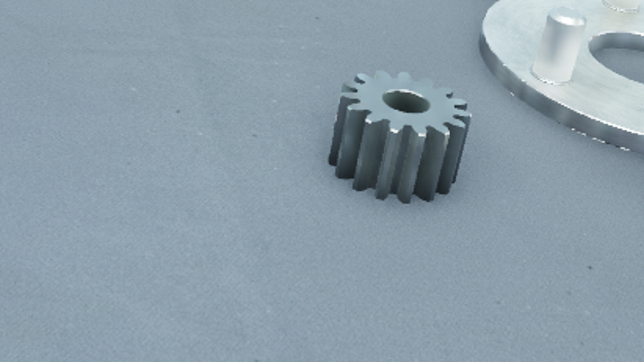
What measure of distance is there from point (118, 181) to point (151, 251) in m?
0.037

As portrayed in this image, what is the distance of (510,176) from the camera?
435 mm

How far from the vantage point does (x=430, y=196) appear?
410mm

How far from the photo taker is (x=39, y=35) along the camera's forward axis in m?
0.466

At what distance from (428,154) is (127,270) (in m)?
0.104

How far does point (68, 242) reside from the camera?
36.2 cm

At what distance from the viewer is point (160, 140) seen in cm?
41.8

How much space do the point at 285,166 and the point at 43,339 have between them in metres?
0.116

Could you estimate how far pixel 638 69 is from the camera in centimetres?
52.8

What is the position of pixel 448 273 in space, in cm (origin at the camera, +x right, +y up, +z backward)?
(3.7, -2.7, -37.9)

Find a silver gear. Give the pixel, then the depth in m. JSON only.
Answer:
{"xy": [398, 113], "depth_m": 0.405}

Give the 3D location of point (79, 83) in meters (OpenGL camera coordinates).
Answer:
(-0.081, 0.032, -0.441)

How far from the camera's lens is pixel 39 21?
1.560 feet

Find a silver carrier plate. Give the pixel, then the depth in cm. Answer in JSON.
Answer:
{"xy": [558, 65], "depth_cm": 48.0}

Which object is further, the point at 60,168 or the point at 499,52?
the point at 499,52

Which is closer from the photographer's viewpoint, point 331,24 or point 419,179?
point 419,179

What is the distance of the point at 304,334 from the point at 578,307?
0.085 meters

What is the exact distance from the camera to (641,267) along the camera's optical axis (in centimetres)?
39.9

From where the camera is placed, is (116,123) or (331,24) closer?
(116,123)
